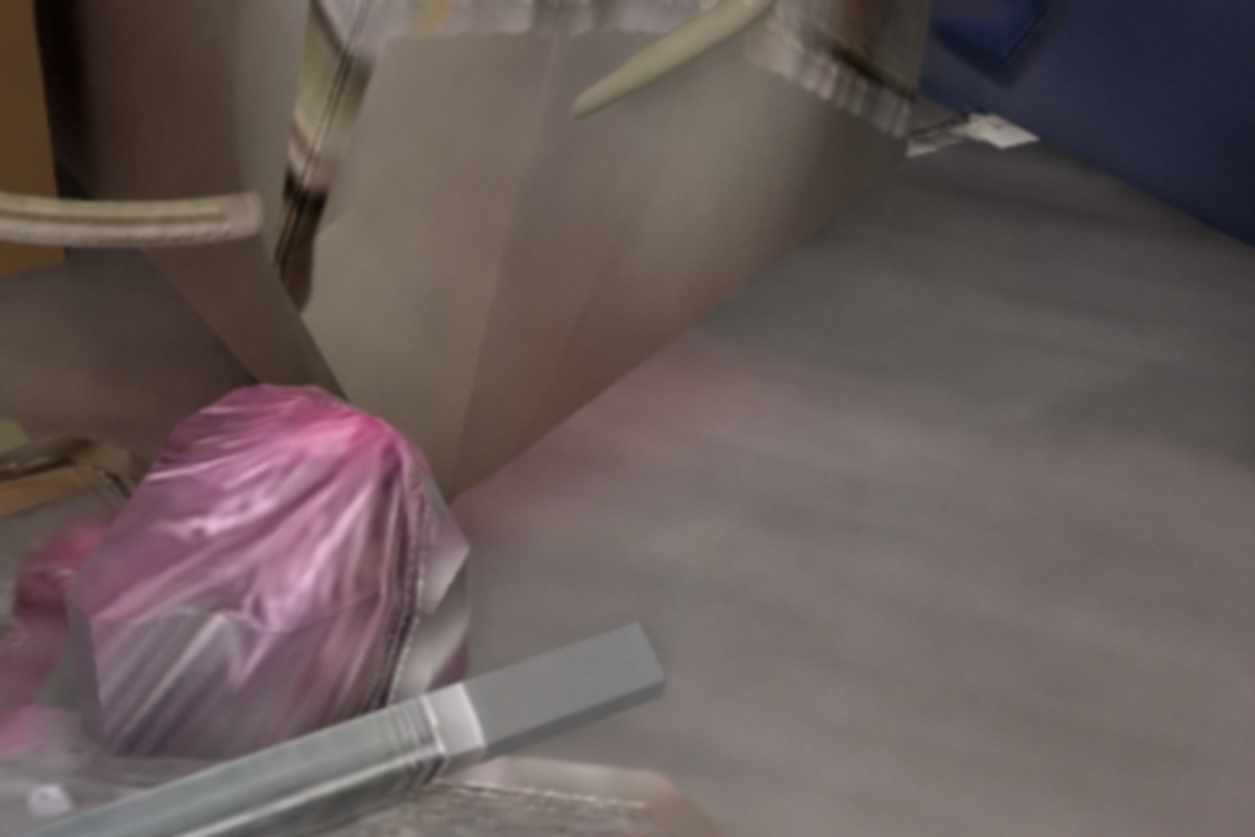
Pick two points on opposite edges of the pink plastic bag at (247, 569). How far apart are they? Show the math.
Physical span: about 14.6 cm
Endpoints: (69, 631), (445, 502)
Apparent span = sqrt((445 - 69)^2 + (631 - 502)^2) = 398 px
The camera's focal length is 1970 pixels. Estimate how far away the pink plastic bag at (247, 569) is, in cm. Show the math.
Depth = focal length * physical span / apparent span = 1970 * 14.6 / 398 = 72.3 cm
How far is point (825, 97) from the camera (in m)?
1.027
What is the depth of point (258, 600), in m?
0.701
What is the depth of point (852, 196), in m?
1.108
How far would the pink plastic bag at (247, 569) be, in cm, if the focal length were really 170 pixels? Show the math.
Depth = focal length * physical span / apparent span = 170 * 14.6 / 398 = 6.2 cm
